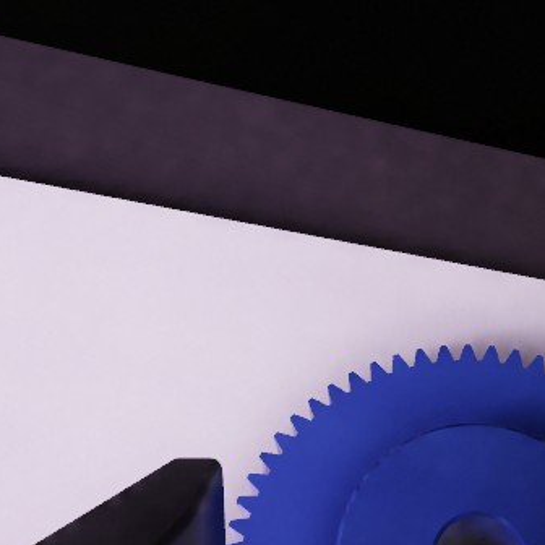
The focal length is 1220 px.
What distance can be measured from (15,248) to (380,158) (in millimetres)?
58

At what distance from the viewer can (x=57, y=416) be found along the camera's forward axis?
0.173 m

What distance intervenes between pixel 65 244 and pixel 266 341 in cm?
3.5

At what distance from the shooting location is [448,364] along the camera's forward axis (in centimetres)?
16.1

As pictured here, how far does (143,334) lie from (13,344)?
1.9cm

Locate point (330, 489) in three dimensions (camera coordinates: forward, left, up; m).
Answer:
(0.155, -0.007, -0.028)

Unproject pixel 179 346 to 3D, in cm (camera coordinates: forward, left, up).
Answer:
(17.6, 1.3, -1.1)

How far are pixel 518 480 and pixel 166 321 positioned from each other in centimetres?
6.0

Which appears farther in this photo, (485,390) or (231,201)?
(231,201)

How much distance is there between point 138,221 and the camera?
0.186m

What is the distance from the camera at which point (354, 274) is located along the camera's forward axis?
7.05 inches

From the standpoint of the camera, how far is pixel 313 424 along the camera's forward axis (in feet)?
0.521

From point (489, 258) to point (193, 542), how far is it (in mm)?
104

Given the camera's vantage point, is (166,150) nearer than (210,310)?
No

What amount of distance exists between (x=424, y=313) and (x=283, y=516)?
3.9 centimetres

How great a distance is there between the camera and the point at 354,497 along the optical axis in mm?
143

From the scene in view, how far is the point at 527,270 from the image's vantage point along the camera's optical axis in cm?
18.4

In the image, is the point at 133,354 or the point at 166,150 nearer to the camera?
the point at 133,354

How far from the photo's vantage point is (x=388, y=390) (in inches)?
6.30

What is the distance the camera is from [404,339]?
0.174 meters

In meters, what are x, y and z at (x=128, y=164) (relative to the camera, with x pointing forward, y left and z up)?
(0.198, 0.023, 0.017)
